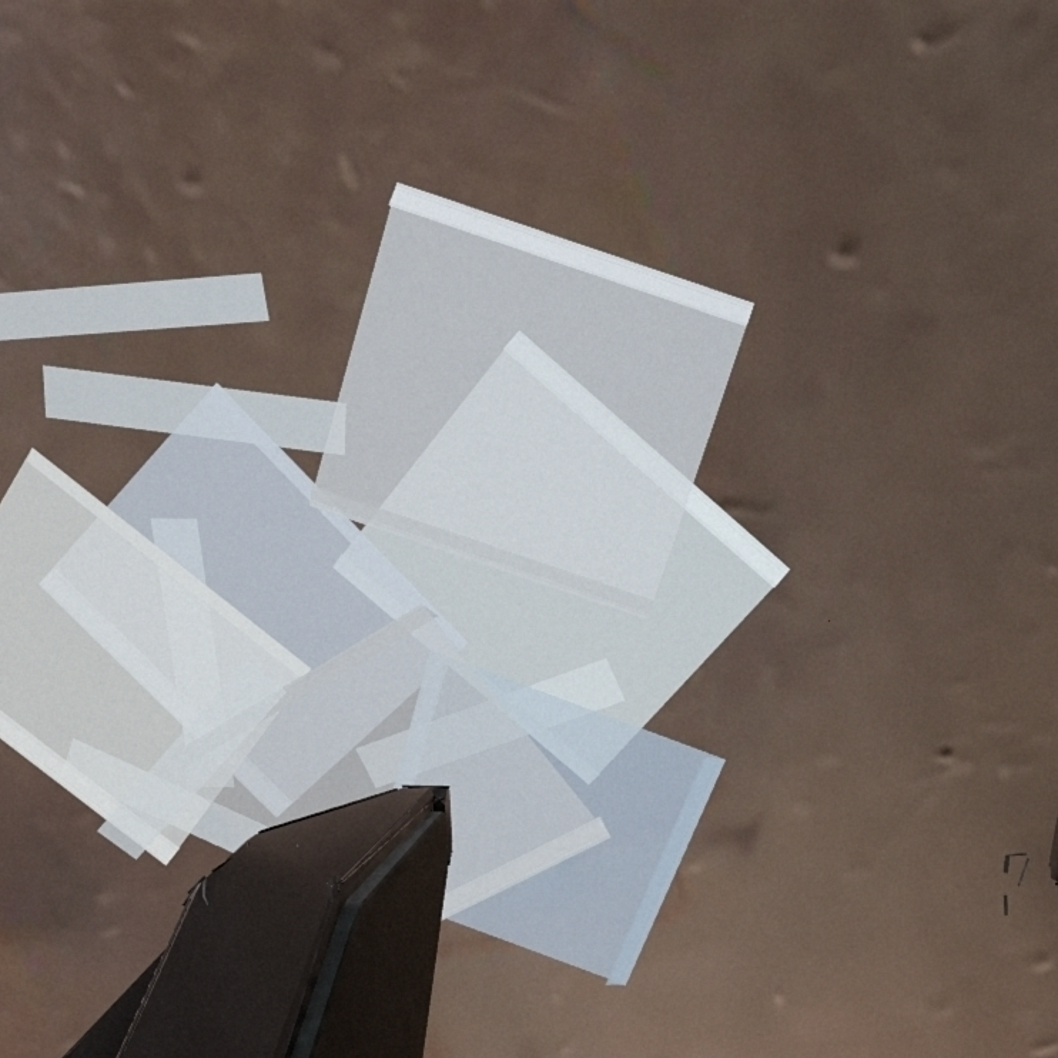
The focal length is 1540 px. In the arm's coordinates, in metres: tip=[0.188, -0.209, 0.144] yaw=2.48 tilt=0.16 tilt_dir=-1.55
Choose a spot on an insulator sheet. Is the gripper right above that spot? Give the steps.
Insulator sheet: pixel (476, 432)
Where the gripper would land: (781, 572)
Offset right in the picture ≈ -0.032 m
Offset up in the picture ≈ 0.015 m
Picture right, in the arm's axes = (cos(yaw), sin(yaw)) = (cos(2.48), sin(2.48)) = (-0.789, 0.614)
Picture up, in the arm's axes = (-sin(yaw), cos(yaw)) = (-0.614, -0.789)
Move = offset right × picture right + offset up × picture up = -0.032 × (-0.789, 0.614) + 0.015 × (-0.614, -0.789) = (0.016, -0.031) m
Goal = tip + move = (0.188, -0.209) + (0.016, -0.031) = (0.204, -0.240) m
Length of the move = √(0.016² + (-0.031)²) = 0.035 m
Lined up (within 0.02 m)? 0.035 ≥ 0.02, so no
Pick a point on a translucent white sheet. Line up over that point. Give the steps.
Translucent white sheet: pixel (207, 752)
Where the gripper would land: (781, 572)
Offset right in the picture ≈ -0.059 m
Offset up in the picture ≈ -0.019 m
Picture right, in the arm's axes = (cos(yaw), sin(yaw)) = (cos(2.48), sin(2.48)) = (-0.789, 0.614)
Picture up, in the arm's axes = (-sin(yaw), cos(yaw)) = (-0.614, -0.789)
Move = offset right × picture right + offset up × picture up = -0.059 × (-0.789, 0.614) + (-0.019) × (-0.614, -0.789) = (0.058, -0.021) m
Goal = tip + move = (0.188, -0.209) + (0.058, -0.021) = (0.246, -0.230) m
Length of the move = √(0.058² + (-0.021)²) = 0.062 m
Lined up before moving (within 0.02 m)? 0.062 ≥ 0.02, so no
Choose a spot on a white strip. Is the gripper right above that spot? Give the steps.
White strip: pixel (39, 312)
Where the gripper would land: (781, 572)
Offset right in the picture ≈ -0.077 m
Offset up in the picture ≈ 0.024 m
Picture right, in the arm's axes = (cos(yaw), sin(yaw)) = (cos(2.48), sin(2.48)) = (-0.789, 0.614)
Picture up, in the arm's axes = (-sin(yaw), cos(yaw)) = (-0.614, -0.789)
Move = offset right × picture right + offset up × picture up = -0.077 × (-0.789, 0.614) + 0.024 × (-0.614, -0.789) = (0.046, -0.066) m
Goal = tip + move = (0.188, -0.209) + (0.046, -0.066) = (0.234, -0.275) m
Length of the move = √(0.046² + (-0.066)²) = 0.080 m
Lined up (within 0.02 m)? 0.080 ≥ 0.02, so no
